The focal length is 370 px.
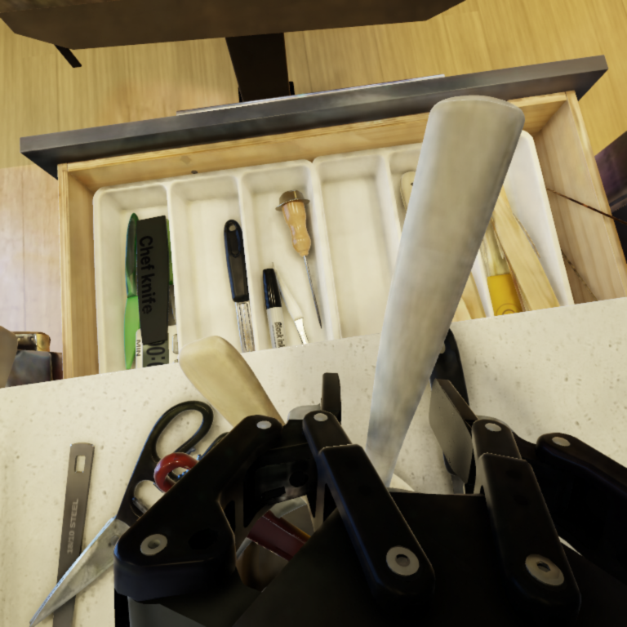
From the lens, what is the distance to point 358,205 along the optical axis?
507 millimetres

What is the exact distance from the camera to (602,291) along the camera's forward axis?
42.3 cm

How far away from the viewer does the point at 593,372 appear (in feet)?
1.028

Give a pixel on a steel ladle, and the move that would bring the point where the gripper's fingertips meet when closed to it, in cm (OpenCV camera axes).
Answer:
[80,486], offset (-22.6, 10.5, 13.6)

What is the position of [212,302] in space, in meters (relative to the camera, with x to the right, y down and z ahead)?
(-0.135, -0.015, 0.489)

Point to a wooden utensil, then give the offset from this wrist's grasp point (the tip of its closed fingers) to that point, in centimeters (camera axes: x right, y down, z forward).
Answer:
(240, 384), offset (-6.0, -1.1, -2.6)

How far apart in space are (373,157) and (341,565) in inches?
19.00

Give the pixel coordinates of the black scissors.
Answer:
[95, 566]

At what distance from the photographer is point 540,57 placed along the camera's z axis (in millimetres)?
1385

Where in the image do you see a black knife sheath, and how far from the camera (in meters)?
(158, 286), 0.476 meters

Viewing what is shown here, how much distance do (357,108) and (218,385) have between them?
38.4cm

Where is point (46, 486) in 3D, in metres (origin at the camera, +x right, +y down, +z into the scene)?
(-0.224, 0.145, 0.308)

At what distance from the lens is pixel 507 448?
10.8 centimetres

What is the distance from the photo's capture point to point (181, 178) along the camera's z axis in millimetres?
470

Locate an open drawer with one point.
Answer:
[353, 110]

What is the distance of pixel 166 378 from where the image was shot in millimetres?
320

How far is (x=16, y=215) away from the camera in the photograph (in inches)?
52.11

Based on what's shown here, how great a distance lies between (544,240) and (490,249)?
0.203 ft

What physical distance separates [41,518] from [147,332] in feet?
0.710

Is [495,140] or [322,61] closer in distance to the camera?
[495,140]

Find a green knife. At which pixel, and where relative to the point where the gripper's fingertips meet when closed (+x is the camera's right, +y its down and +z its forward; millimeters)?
(130, 335), offset (-269, -10, 306)

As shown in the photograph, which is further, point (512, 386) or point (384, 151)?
point (384, 151)

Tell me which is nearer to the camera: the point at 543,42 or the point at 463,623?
the point at 463,623
